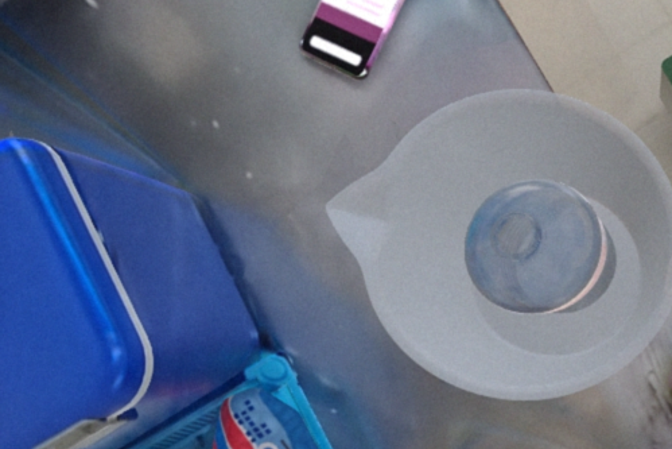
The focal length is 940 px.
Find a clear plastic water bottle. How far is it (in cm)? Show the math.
Pixel: (555, 246)
Endpoints: (540, 179), (540, 313)
Size in pixels = 313 - 179 = 134 px
Actual size ≈ 8.7 cm
Distance from the camera = focal length × actual size / size in pixels = 940 × 8.7 / 134 = 61.0 cm
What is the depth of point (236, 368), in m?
0.855
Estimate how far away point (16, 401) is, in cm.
64.9
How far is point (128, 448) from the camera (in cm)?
88.2
